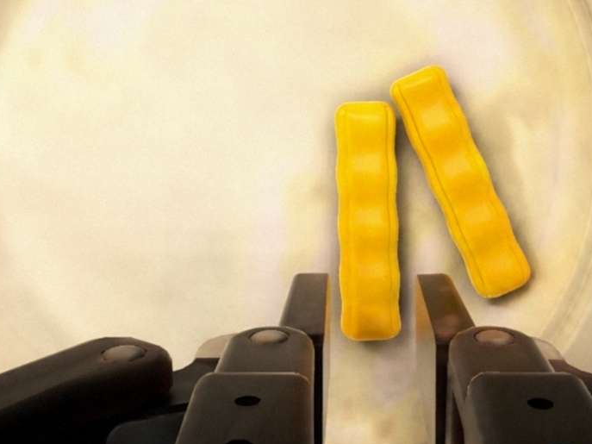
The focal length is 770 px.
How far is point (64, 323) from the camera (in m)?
0.179
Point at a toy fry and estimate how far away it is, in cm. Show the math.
Location: (370, 268)
Edges: (364, 101), (371, 339)
Apparent size = sqrt((371 - 364)^2 + (339 - 101)^2) = 238 px
Real size ≈ 5.2 cm
Distance from the camera = focal length * real size / apparent size = 770 * 5.2 / 238 = 16.8 cm
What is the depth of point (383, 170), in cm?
16.7
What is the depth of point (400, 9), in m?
0.176
